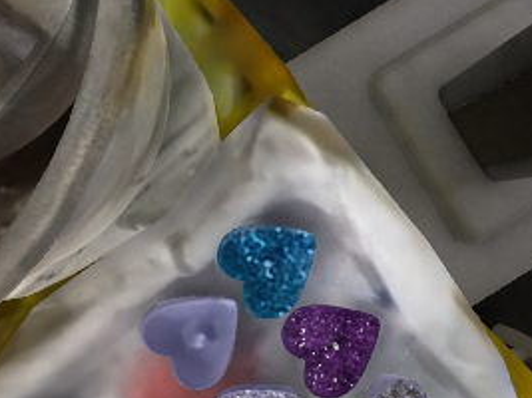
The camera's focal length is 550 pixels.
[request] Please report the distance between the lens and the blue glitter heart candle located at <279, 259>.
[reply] About 21.1 cm.
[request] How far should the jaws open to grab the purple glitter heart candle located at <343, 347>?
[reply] About 3.5 cm.
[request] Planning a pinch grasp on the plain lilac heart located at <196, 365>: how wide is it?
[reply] About 3.5 cm.
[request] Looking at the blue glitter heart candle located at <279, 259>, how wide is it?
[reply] About 3.3 cm.
